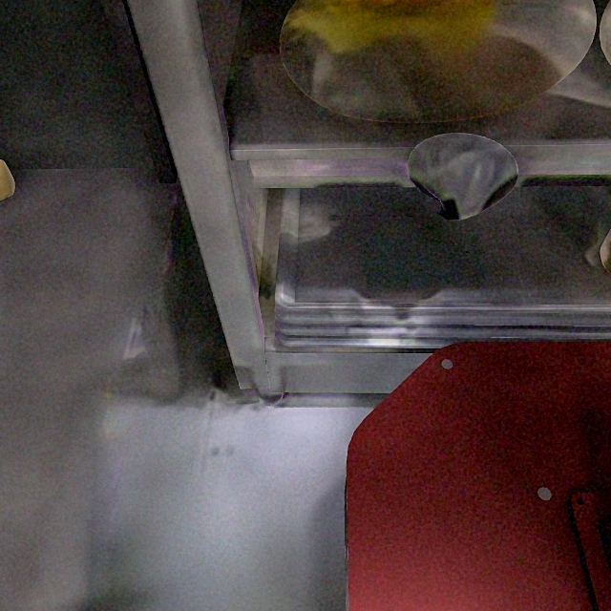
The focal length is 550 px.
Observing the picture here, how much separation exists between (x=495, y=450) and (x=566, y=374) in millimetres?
123

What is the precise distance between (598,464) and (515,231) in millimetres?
392

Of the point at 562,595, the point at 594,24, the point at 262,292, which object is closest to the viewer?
the point at 562,595

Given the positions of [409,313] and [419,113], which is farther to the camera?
[409,313]

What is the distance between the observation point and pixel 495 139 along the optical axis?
53.1 cm

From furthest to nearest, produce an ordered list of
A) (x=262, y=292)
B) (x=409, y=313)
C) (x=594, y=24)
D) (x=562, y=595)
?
(x=262, y=292), (x=409, y=313), (x=594, y=24), (x=562, y=595)

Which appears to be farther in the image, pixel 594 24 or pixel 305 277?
pixel 305 277

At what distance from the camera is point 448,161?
51.6 cm

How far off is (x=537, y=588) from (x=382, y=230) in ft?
1.680

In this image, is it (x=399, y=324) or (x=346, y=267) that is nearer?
(x=399, y=324)

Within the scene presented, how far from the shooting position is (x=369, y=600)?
1.534ft

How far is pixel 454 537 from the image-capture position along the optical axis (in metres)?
0.495

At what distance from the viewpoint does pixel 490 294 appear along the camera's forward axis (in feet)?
2.456

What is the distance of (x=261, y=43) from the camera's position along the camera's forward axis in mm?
652

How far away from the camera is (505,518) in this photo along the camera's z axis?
50.3 centimetres

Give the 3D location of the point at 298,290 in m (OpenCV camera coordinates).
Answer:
(-0.010, -0.020, 0.765)

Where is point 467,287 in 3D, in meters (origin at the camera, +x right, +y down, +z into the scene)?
(0.221, -0.024, 0.757)

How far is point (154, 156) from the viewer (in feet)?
3.966

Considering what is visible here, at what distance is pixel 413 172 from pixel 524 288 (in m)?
0.309

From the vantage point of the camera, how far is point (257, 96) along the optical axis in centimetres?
58.8

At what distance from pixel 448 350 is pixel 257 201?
0.398 m

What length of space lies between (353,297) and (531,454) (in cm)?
30.8

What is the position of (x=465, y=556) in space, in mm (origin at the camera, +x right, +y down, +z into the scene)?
(140, 220, 486)
